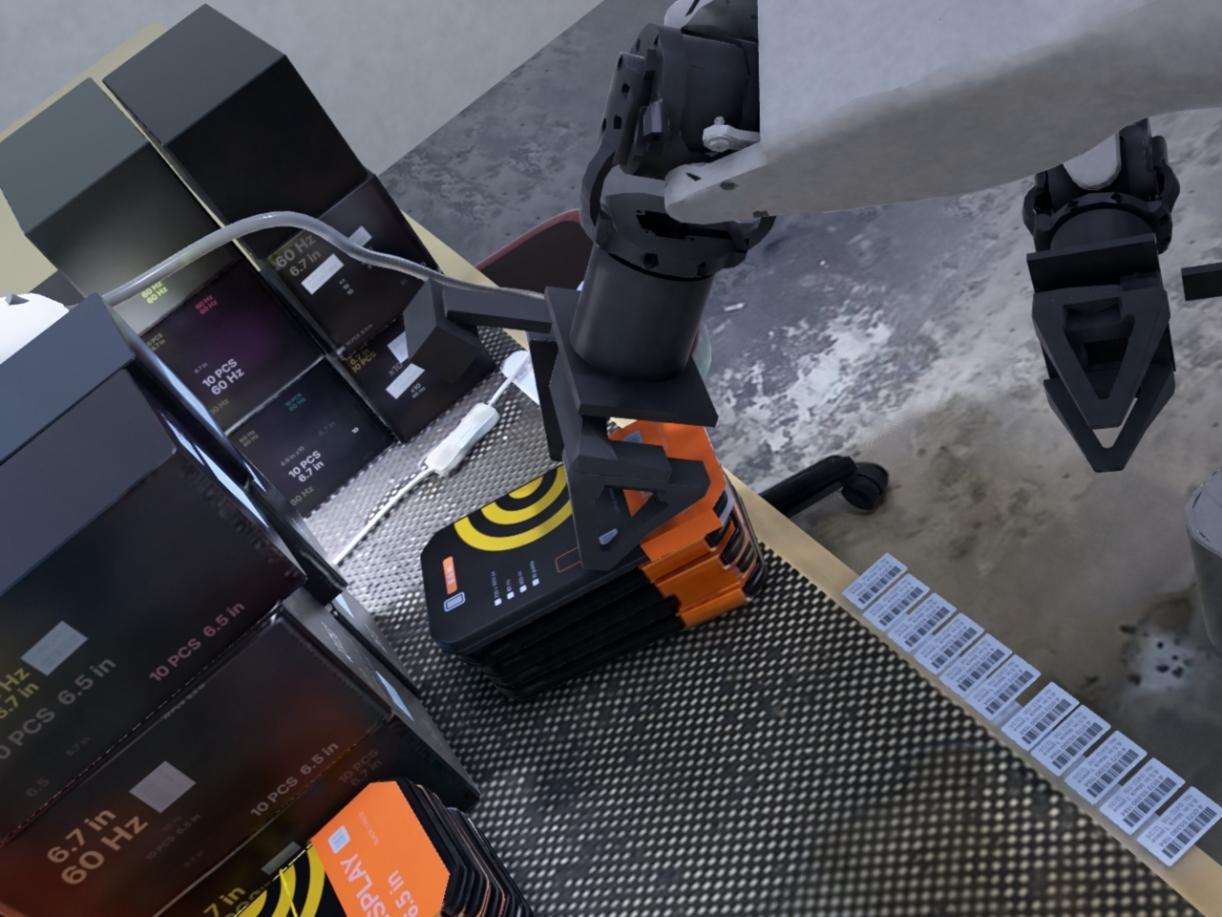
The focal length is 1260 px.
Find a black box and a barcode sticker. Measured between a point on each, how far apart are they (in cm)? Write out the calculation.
Black box: at (467, 610), depth ≈ 64.5 cm
Barcode sticker: at (1085, 735), depth ≈ 55.8 cm
Gap across the image ≈ 28.8 cm
Depth gap = 64.5 - 55.8 = 8.7 cm
Total distance = √(gap across the image² + depth gap²) = √(28.8² + 8.7²) = 30.1 cm
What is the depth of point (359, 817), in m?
0.614
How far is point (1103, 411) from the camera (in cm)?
64.0
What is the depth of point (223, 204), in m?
0.766
